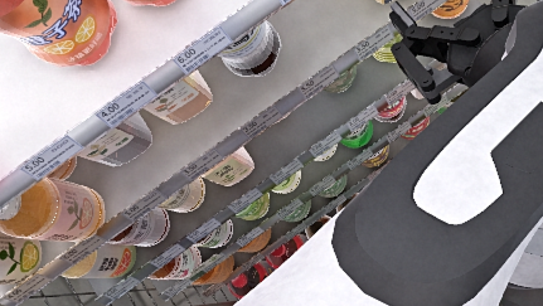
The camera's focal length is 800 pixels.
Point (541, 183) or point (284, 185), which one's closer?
Point (541, 183)

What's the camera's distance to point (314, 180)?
138.2 centimeters

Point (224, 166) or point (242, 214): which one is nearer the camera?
Point (224, 166)

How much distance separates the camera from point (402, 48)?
64.6 centimeters

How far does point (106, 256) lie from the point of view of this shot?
105.5 centimeters

